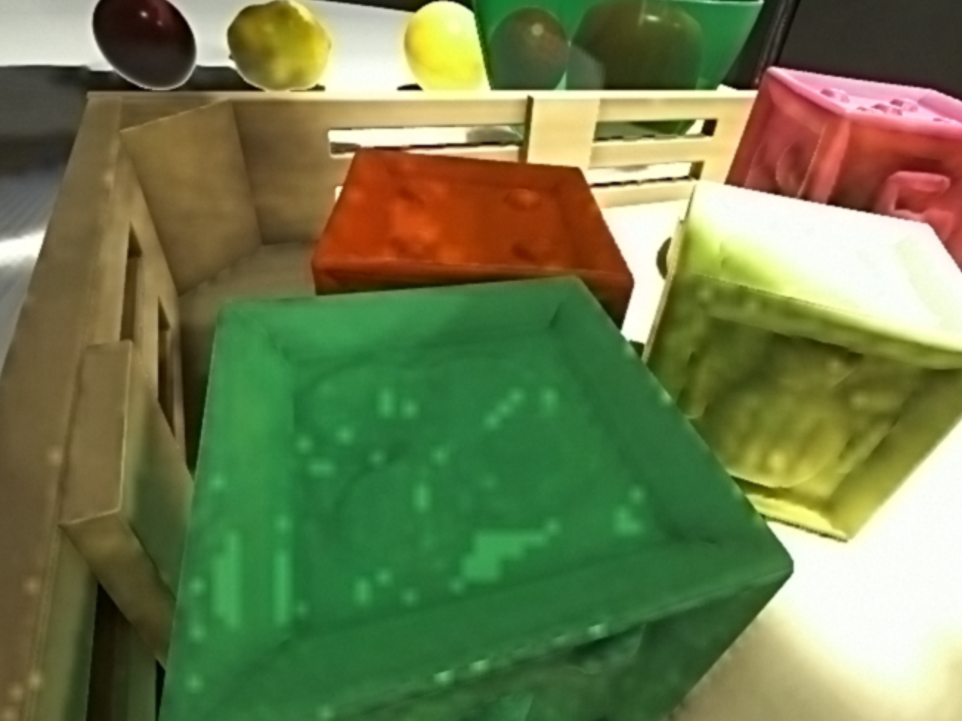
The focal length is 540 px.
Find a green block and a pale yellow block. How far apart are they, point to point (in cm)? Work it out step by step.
Green block: pixel (373, 500), depth ≈ 5.4 cm
Pale yellow block: pixel (853, 390), depth ≈ 9.9 cm
Offset across the image ≈ 7.6 cm
Depth offset = 9.9 - 5.4 = 4.5 cm
Distance = √(offset across the image² + depth offset²) = √(7.6² + 4.5²) = 8.8 cm
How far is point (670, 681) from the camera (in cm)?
6.8
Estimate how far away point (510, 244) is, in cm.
10.3
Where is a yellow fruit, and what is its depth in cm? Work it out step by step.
Location: (271, 37)
Edge pixels: (229, 50), (330, 40)
Span in the image = √((330 - 229)² + (50 - 40)²) = 101 px
Real span ≈ 6.0 cm
Depth = focal length × real span / span in the image = 540 × 6.0 / 101 = 32.1 cm
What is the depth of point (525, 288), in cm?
8.3
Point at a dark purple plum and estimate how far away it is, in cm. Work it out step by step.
Location: (155, 50)
Edge pixels: (114, 69), (175, 7)
Span in the image = √((175 - 114)² + (69 - 7)²) = 87 px
Real span ≈ 5.0 cm
Depth = focal length × real span / span in the image = 540 × 5.0 / 87 = 31.0 cm
